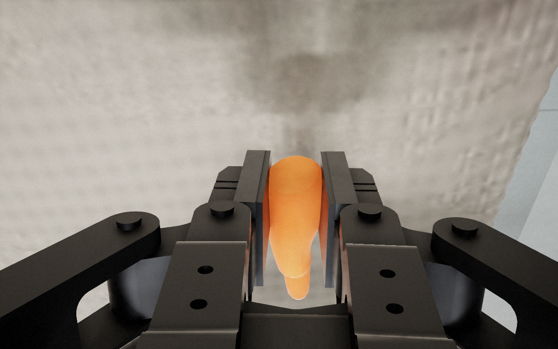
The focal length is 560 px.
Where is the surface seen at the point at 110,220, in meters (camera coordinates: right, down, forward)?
(-0.034, 0.009, 0.114)

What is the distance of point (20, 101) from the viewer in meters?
0.18

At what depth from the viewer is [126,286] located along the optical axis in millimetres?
112

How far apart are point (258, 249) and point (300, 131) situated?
67mm

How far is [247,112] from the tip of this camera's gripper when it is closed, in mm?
38

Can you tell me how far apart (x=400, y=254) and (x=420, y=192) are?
0.404ft

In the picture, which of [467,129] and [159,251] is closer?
[159,251]

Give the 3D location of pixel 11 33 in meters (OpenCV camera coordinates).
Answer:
(-0.075, -0.040, 0.159)

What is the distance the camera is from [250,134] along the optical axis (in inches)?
7.43

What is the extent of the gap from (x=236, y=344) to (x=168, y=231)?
5.3cm

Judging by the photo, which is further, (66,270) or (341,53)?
(341,53)

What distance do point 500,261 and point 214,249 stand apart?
5.1cm

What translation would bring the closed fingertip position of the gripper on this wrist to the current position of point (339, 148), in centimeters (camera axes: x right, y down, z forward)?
(1.7, -1.4, 3.7)

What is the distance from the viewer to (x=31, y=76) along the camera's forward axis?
17.1 cm

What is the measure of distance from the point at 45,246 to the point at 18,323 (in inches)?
6.38

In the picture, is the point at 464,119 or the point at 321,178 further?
the point at 464,119

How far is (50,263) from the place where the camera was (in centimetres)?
9.9

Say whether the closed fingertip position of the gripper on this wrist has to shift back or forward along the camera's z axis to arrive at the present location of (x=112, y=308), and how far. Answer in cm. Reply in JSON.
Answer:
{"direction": "back", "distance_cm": 4.0}

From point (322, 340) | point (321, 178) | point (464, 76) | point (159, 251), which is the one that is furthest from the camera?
point (464, 76)

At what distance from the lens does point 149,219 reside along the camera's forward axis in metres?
0.12

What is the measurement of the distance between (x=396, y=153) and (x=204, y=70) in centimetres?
7.3

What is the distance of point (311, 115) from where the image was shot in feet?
0.60

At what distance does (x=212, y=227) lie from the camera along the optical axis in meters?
0.11

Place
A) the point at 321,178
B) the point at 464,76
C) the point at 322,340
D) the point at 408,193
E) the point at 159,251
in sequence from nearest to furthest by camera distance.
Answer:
the point at 322,340 < the point at 159,251 < the point at 321,178 < the point at 464,76 < the point at 408,193

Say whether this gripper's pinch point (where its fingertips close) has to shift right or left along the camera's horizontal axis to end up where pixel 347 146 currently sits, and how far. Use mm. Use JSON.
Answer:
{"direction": "right", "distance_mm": 19}

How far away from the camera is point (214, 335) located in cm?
7.0

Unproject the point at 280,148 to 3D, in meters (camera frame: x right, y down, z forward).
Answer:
(0.000, -0.009, 0.194)
